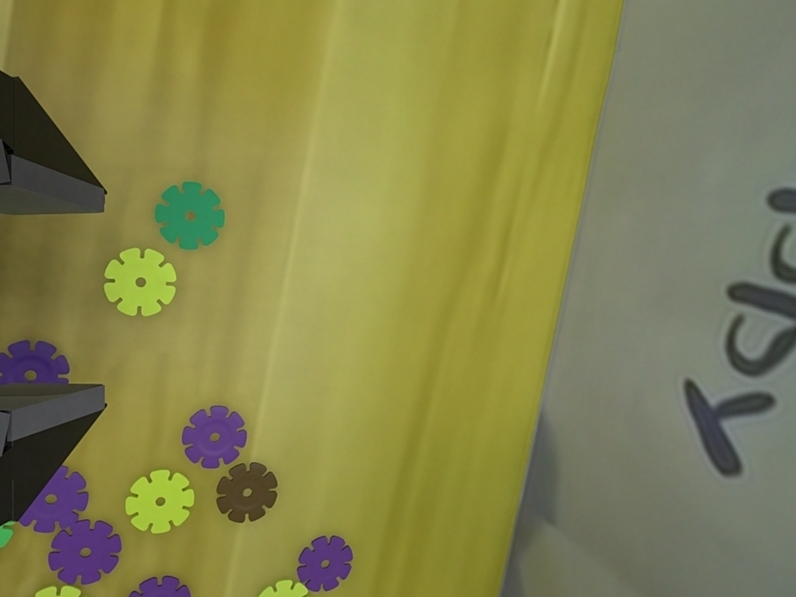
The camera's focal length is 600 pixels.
The teal snowflake block @ [183, 228] is at a depth of 28.5 cm.
The lime snowflake block @ [141, 269] is at a depth of 28.1 cm.
The spot at pixel [240, 433] is at a depth of 30.6 cm.
The spot at pixel [224, 504] is at a depth of 30.8 cm.
Along its own axes, the gripper should go toward the spot at pixel [240, 433] by 0.5 cm right and 6.8 cm down.
